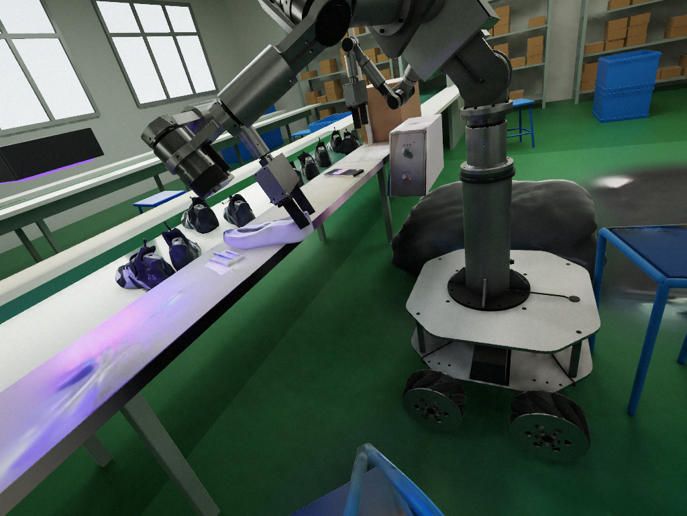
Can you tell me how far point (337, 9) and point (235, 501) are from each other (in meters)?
1.236

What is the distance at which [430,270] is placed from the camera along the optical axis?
4.267 ft

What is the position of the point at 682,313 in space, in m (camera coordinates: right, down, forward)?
(1.270, 0.207, 1.302)

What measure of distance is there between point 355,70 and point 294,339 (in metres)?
1.181

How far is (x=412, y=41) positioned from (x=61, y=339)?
3.396 feet

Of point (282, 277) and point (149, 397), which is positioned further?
point (282, 277)

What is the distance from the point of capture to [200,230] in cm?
124.3

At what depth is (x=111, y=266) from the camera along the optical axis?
1.147m

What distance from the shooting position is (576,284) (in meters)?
1.068

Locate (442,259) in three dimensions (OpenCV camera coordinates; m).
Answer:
(0.384, 0.007, 1.350)

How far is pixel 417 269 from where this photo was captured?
173.4 cm

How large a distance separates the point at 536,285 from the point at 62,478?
172.9cm

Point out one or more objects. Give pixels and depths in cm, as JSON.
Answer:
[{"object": "blue metal-framed furniture", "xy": [652, 258], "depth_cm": 86.4}, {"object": "white shoe sole", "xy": [273, 233], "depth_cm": 91.5}]

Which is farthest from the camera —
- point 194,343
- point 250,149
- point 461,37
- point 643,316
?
point 194,343

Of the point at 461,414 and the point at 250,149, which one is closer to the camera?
the point at 250,149

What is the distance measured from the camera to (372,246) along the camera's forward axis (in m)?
2.282

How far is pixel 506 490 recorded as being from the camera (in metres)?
0.908

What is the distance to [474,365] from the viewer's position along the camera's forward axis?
3.274ft
